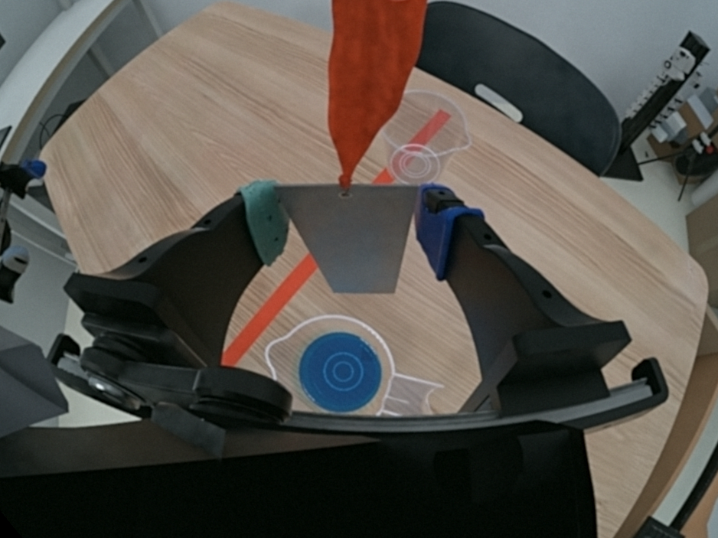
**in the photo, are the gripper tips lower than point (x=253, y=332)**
No.

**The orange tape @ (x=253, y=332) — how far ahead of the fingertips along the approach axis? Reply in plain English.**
Depth-wise, along the approach, the orange tape @ (x=253, y=332) lies in front of the fingers by 64 millimeters.

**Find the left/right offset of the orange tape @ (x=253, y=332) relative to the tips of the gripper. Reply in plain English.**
Seen from the wrist camera, the orange tape @ (x=253, y=332) is offset from the fingertips by 125 millimeters to the left.

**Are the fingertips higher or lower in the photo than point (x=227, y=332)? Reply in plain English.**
The fingertips are higher in the photo.

